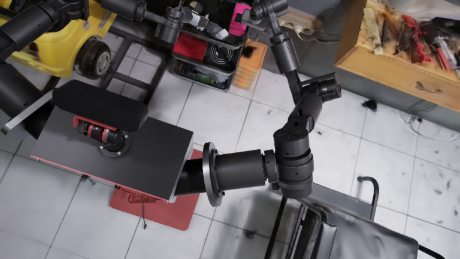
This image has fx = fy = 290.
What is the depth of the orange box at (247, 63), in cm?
172.7
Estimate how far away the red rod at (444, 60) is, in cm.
110.0
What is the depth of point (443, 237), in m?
1.911
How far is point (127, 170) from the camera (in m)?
0.649
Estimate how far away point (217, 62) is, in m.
1.658
